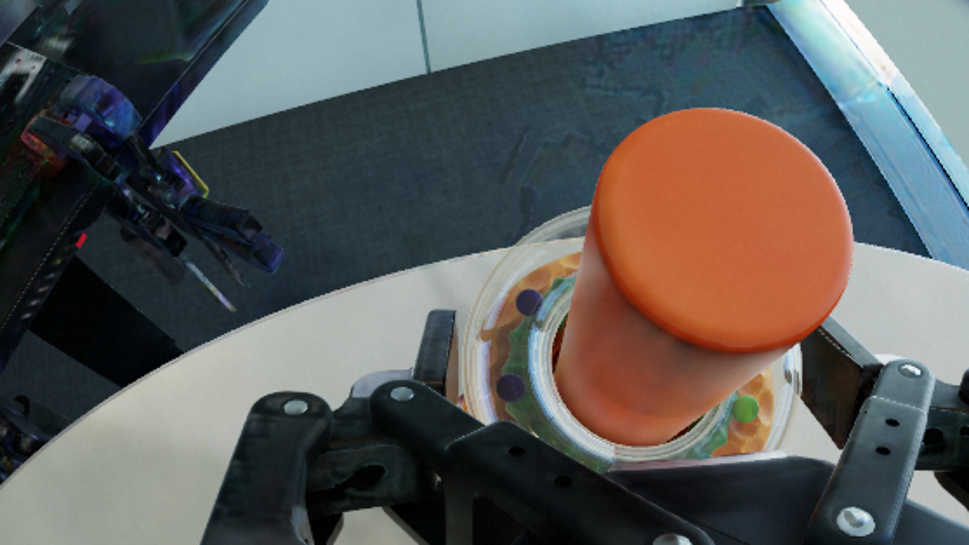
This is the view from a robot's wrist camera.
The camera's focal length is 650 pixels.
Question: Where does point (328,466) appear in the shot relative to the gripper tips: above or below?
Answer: below

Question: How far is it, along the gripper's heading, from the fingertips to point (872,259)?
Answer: 0.120 metres

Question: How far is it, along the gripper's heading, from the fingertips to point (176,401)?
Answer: 0.072 metres

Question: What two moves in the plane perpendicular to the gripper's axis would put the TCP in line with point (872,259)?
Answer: right by 0.155 metres, down by 0.031 metres

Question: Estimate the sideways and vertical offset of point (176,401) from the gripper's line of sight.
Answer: left by 0.180 metres, down by 0.078 metres

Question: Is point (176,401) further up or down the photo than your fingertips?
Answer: down

